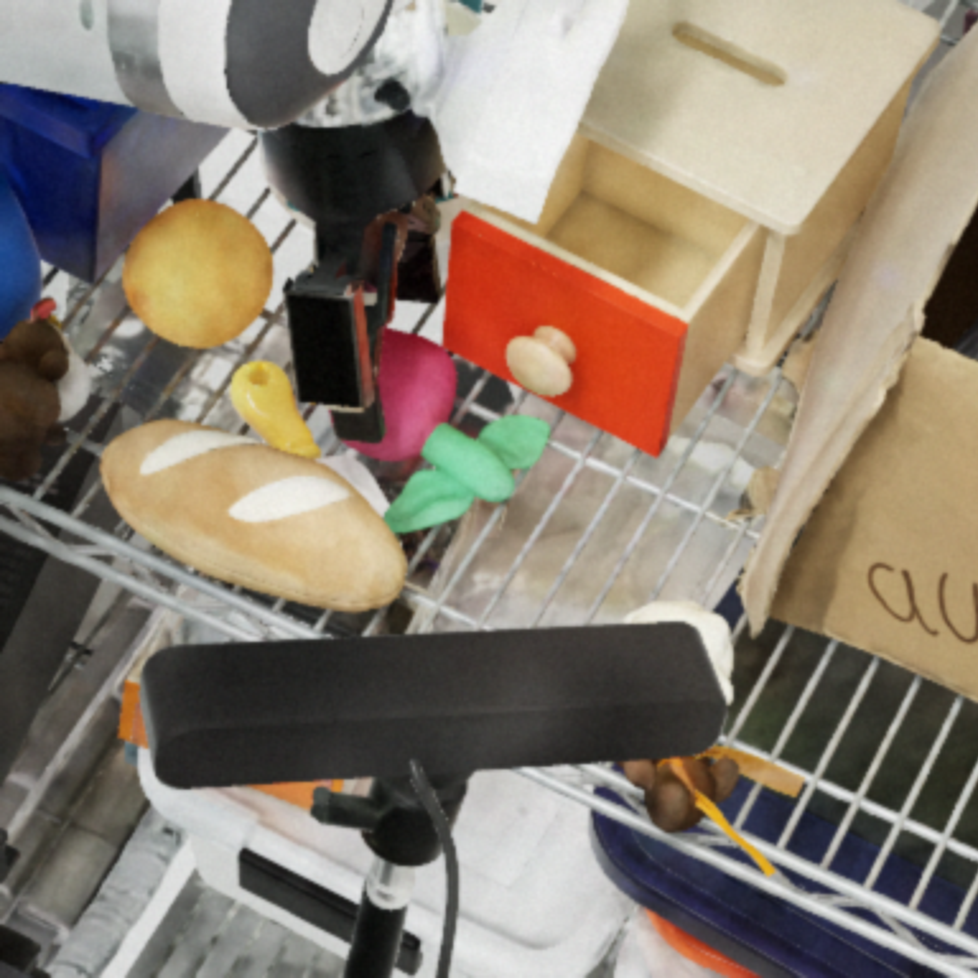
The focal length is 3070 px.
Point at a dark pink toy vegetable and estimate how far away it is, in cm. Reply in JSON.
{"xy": [416, 375], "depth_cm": 135.8}
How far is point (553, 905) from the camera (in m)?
1.724
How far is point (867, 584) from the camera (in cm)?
129.9
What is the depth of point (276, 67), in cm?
108.4
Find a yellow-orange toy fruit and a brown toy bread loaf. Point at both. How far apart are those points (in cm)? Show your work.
Yellow-orange toy fruit: pixel (197, 289), depth ~ 135.7 cm
Brown toy bread loaf: pixel (329, 556), depth ~ 129.1 cm
Gap across the image ~ 13.4 cm
Depth gap = 135.7 - 129.1 = 6.6 cm
Straight-line distance = sqrt(gap across the image**2 + depth gap**2) = sqrt(13.4**2 + 6.6**2) = 14.9 cm
